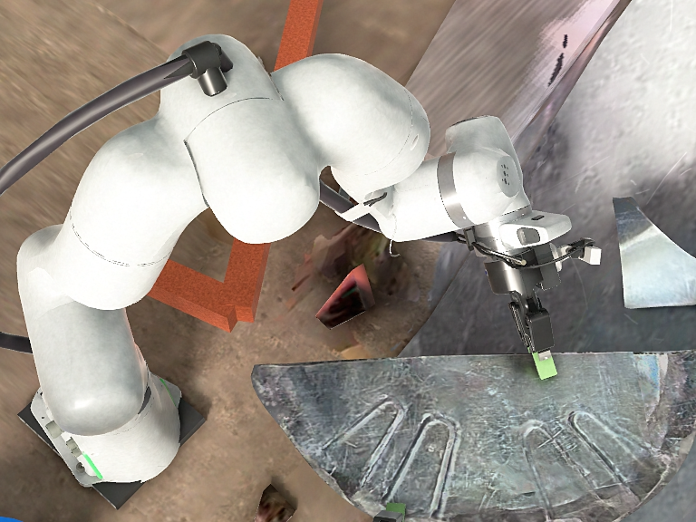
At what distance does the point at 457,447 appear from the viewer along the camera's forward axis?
135.7 centimetres

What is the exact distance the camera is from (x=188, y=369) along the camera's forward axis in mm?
1535

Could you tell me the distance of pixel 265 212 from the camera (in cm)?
94.3

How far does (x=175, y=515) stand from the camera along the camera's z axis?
1.42 meters

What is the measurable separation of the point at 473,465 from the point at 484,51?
2.542 feet

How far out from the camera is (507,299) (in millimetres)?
1584

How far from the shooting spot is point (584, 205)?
1.67 meters

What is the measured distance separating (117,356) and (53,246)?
0.14 metres

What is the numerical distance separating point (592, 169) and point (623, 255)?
195 mm

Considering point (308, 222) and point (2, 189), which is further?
point (308, 222)

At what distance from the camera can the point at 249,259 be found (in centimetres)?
145.4

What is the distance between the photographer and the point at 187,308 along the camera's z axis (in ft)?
4.75

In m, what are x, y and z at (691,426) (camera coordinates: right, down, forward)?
(0.453, 0.218, 1.379)

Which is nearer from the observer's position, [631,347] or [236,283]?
[236,283]

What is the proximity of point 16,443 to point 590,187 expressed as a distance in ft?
3.16

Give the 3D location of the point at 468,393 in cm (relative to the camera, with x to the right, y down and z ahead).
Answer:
(16.0, 17.7, 139.4)

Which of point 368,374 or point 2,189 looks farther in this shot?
point 368,374

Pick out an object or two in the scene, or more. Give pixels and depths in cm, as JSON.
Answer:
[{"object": "small silver metal offcut", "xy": [658, 279], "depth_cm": 156.3}, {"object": "small brown scrap", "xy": [274, 511], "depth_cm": 140.3}, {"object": "red black scrap", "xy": [352, 290], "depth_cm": 156.1}]
